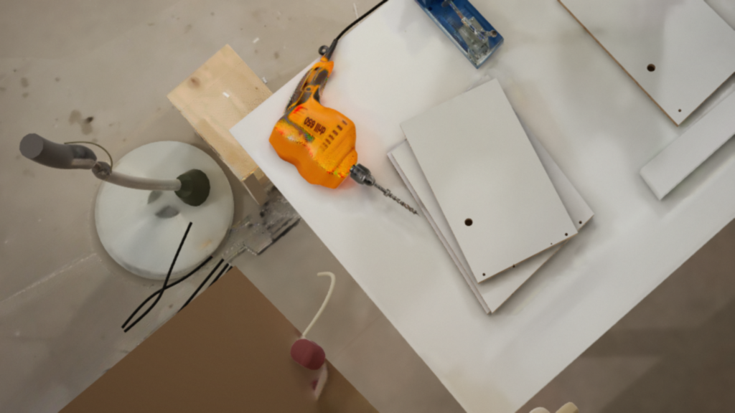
- Quick one: depth of the surface at (x=498, y=238)?
Options: 2.5 m | 1.2 m
- 2.5 m
- Find the real distance, not the image one, between the floor lamp stand located at (x=181, y=190) and the orange corded drill located at (x=300, y=137).
Options: 1.4 m | 2.2 m | 0.9 m
- 0.9 m
- Give me the range from the camera to the blue pocket hole jig located at (x=477, y=49).
Options: 2.6 m | 1.3 m | 0.6 m
- 2.6 m
- Between the floor lamp stand located at (x=181, y=190) and the orange corded drill located at (x=300, y=137), which is nearer the lens?
Options: the orange corded drill | the floor lamp stand
- the orange corded drill
- Give an estimate of the distance between the surface at (x=166, y=237) and the large white board located at (x=505, y=228).
Options: 0.7 m | 1.3 m
- 1.3 m
